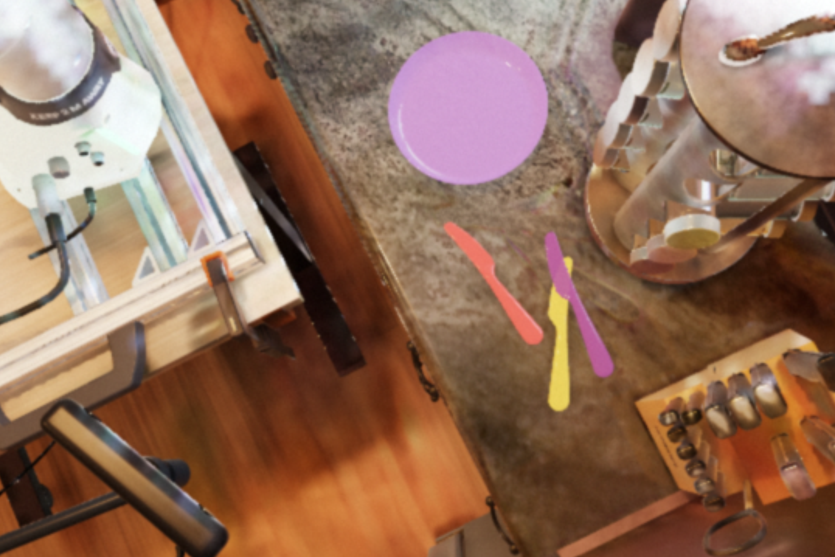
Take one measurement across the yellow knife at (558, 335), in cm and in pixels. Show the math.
True span ≈ 13.4 cm
Opposite edges: (558, 293), (558, 411)
Span in the image = 411 − 293 = 118 px
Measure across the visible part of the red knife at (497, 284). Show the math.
True span ≈ 17.1 cm
Opposite edges: (453, 223), (539, 342)
Span in the image = √((539 − 453)² + (342 − 223)²) = 147 px
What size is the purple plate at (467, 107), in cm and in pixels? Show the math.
True span ≈ 18.5 cm
Opposite edges: (411, 164), (524, 51)
Span in the image = √((524 − 411)² + (164 − 51)²) = 160 px
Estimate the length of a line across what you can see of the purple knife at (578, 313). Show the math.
True span ≈ 17.1 cm
Opposite edges: (544, 239), (607, 376)
Span in the image = √((607 − 544)² + (376 − 239)²) = 151 px
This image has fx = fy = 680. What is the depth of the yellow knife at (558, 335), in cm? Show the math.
Distance from the camera = focal length × true span ÷ span in the image = 680 × 13.4 ÷ 118 = 77.2 cm
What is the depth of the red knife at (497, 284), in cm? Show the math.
Distance from the camera = focal length × true span ÷ span in the image = 680 × 17.1 ÷ 147 = 79.1 cm
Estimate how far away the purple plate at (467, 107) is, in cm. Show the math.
Distance from the camera = focal length × true span ÷ span in the image = 680 × 18.5 ÷ 160 = 78.6 cm
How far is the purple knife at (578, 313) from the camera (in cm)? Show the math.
Distance from the camera = focal length × true span ÷ span in the image = 680 × 17.1 ÷ 151 = 77.0 cm
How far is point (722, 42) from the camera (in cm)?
45.4
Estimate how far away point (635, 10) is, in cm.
75.6
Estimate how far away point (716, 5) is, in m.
0.457
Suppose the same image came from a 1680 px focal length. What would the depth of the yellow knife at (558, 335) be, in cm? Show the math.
Distance from the camera = focal length × true span ÷ span in the image = 1680 × 13.4 ÷ 118 = 190.8 cm
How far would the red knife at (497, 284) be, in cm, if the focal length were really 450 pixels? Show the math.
Distance from the camera = focal length × true span ÷ span in the image = 450 × 17.1 ÷ 147 = 52.3 cm
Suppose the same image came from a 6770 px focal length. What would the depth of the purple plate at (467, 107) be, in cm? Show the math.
Distance from the camera = focal length × true span ÷ span in the image = 6770 × 18.5 ÷ 160 = 782.8 cm
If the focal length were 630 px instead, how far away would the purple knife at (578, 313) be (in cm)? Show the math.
Distance from the camera = focal length × true span ÷ span in the image = 630 × 17.1 ÷ 151 = 71.3 cm
